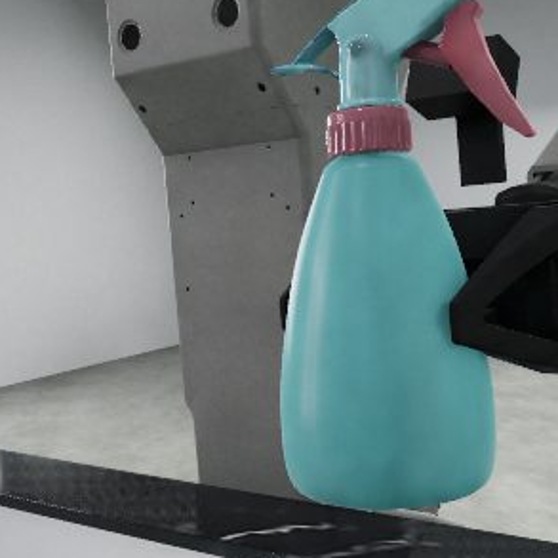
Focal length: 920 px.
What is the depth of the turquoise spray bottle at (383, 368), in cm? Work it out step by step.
Actual size ≈ 12.7 cm
Endpoints: (367, 152), (395, 510)
Size in pixels = √((395 - 367)² + (510 - 152)²) = 359 px
Depth = focal length · actual size / size in pixels = 920 · 12.7 / 359 = 32.5 cm
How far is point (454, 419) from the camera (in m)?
0.322
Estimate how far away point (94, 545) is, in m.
0.665
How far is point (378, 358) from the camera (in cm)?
31.9
